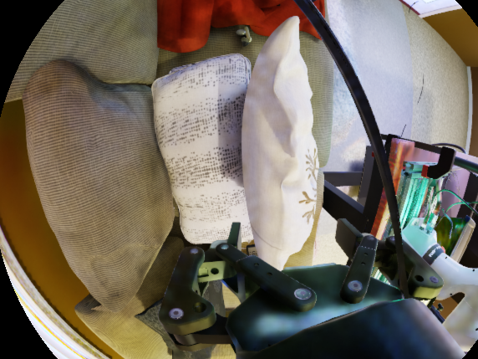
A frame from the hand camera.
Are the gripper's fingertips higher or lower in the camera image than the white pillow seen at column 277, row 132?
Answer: Lower
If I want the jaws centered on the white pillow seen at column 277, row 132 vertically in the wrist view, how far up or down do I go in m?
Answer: 0.086 up
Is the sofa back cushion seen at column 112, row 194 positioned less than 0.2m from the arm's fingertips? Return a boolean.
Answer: False
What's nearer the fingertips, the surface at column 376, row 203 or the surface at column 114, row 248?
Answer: surface at column 114, row 248
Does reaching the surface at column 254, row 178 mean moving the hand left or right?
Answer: left
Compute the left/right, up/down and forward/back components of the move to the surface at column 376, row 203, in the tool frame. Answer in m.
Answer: 0.321 right, then 0.088 down, then 0.278 forward
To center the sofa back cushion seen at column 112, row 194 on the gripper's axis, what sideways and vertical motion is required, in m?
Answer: 0.326 left, then 0.014 down
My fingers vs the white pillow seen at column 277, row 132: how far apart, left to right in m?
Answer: 0.005 left
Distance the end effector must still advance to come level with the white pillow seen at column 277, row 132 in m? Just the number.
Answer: 0.067
